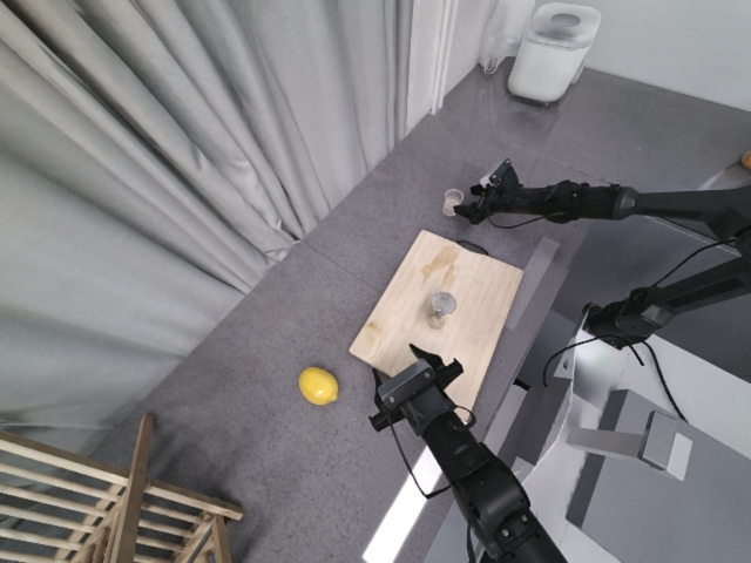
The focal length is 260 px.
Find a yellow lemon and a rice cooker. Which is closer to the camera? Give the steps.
Yellow lemon: at (310, 385), depth ≈ 52.2 cm
Rice cooker: at (545, 80), depth ≈ 87.5 cm
Compare the depths: 52.2 < 87.5
Closer: yellow lemon
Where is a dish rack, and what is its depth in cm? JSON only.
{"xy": [120, 535], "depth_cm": 31.1}
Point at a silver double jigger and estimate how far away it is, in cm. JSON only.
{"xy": [440, 306], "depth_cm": 55.0}
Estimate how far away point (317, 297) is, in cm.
67.0
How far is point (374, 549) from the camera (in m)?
0.46
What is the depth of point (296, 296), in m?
0.68
